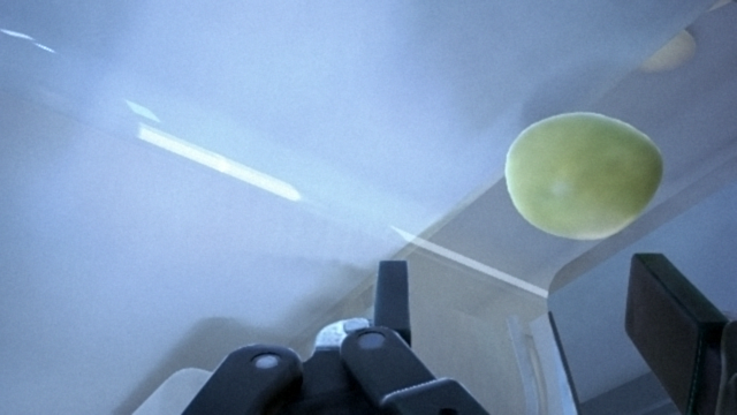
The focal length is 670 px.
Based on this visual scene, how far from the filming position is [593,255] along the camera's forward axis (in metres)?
0.577

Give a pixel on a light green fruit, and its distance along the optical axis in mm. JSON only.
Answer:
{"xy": [591, 175], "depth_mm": 175}

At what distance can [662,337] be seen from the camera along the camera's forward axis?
5.65 inches

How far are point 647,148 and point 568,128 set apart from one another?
0.88 inches

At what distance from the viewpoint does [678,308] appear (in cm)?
13.5

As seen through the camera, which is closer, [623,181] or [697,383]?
[697,383]

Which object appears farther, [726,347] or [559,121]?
[559,121]

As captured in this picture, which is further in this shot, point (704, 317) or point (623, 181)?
point (623, 181)

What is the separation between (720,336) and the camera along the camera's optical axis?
127mm

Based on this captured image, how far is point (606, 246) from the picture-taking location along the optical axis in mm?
568

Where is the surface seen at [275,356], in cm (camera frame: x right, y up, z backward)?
(-1.6, -2.6, -11.9)

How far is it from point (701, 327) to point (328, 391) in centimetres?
7.1

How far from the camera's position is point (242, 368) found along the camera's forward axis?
0.114 metres

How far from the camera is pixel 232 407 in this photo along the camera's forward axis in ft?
0.340

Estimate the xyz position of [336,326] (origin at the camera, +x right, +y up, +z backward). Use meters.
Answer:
(-0.006, -0.024, -0.137)

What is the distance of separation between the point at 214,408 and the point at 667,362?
3.72 inches

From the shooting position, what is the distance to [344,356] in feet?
0.393
